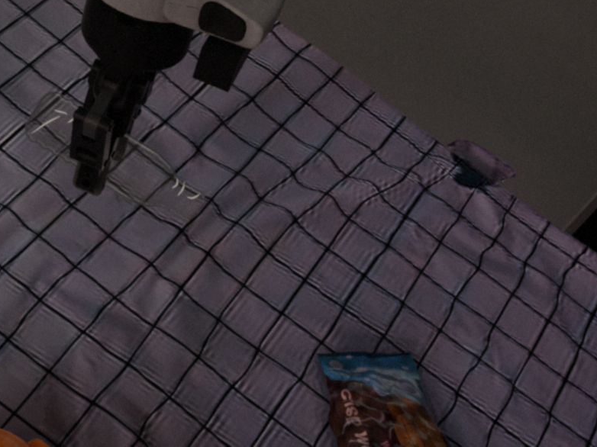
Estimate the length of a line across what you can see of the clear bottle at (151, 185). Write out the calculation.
Actual size: about 3.7 cm
Edges: (140, 204), (166, 160)
Apparent size = sqrt((166 - 140)^2 + (204 - 160)^2) = 51 px
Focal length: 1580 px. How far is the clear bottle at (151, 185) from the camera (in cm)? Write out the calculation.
Depth = focal length * actual size / apparent size = 1580 * 3.7 / 51 = 114.6 cm
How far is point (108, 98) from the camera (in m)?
1.048
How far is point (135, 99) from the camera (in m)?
1.074
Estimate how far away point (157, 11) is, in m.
1.002
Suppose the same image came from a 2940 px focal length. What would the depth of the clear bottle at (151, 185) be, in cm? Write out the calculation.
Depth = focal length * actual size / apparent size = 2940 * 3.7 / 51 = 213.3 cm
